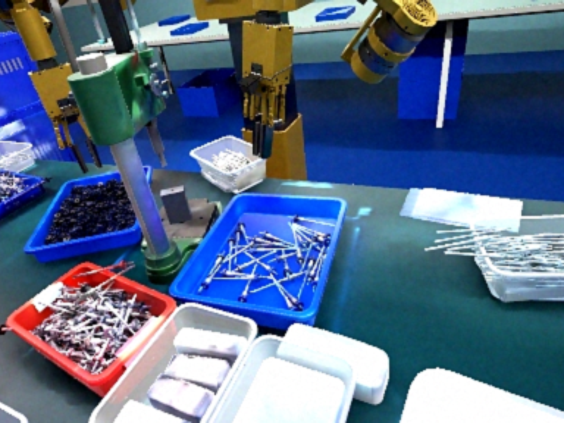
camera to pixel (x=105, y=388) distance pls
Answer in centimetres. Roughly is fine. 46 cm
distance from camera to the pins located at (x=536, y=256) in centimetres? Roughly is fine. 58 cm
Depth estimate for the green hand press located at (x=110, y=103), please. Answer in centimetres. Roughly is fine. 50 cm
